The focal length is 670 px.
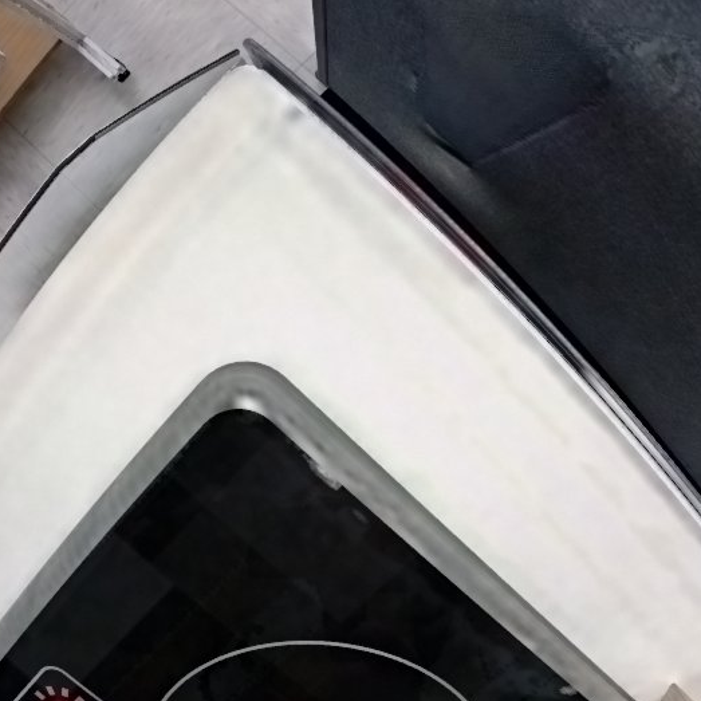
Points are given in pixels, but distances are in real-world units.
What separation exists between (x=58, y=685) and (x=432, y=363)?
139 mm

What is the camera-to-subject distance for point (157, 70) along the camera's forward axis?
79.3 centimetres

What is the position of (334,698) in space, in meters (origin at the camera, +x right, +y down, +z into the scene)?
(-0.005, 0.092, 0.163)

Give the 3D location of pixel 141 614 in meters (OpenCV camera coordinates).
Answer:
(-0.055, 0.067, 0.160)

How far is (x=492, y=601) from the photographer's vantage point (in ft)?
0.514

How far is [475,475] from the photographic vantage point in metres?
0.156

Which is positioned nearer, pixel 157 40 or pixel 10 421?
pixel 10 421

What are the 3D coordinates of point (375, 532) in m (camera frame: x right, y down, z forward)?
(0.006, 0.043, 0.155)

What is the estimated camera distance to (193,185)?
0.486 ft

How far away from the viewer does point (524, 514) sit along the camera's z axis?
15.7 cm

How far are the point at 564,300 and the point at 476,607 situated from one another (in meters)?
0.612

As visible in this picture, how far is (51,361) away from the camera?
0.509 ft

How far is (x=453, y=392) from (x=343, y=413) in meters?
0.026

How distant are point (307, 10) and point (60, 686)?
80.7 centimetres

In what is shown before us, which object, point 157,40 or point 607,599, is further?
point 157,40

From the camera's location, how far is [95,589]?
6.28 inches

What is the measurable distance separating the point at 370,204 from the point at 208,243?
1.47 inches

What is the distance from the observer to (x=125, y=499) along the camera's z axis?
0.509 feet

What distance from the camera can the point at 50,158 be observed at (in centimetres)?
81.3

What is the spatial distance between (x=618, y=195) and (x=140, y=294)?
33.6 centimetres

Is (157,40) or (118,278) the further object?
(157,40)
